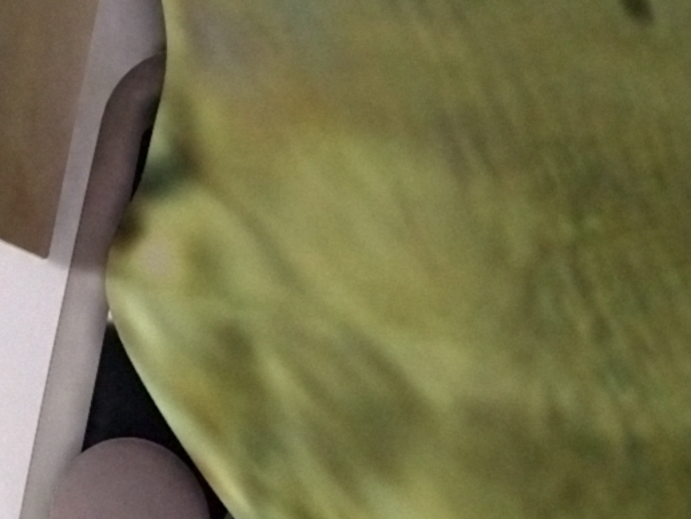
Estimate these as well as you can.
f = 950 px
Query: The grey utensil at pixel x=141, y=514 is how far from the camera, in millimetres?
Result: approximately 139 millimetres
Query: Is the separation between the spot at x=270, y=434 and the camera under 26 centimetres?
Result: yes
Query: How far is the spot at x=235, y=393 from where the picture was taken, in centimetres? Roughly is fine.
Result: approximately 14 centimetres
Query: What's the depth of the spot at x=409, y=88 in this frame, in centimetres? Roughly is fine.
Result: approximately 14 centimetres
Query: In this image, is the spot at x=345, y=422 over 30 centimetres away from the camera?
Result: no
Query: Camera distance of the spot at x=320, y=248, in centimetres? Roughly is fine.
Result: approximately 14 centimetres
